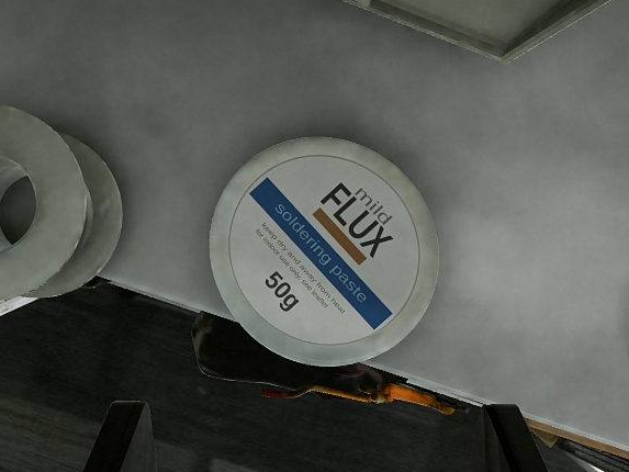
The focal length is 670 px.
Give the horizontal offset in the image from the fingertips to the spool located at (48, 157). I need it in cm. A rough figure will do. Left by 7 cm.
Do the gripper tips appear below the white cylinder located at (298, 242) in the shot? Yes.
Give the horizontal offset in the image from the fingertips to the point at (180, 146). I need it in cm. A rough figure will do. Left by 4 cm.
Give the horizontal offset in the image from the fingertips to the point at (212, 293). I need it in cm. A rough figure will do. Left by 3 cm.
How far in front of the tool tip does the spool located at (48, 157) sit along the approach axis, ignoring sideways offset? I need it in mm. Around 48 mm.
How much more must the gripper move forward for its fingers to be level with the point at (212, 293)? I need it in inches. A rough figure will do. Around 2 in.
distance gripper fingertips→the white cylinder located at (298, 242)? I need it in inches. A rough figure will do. Around 2 in.
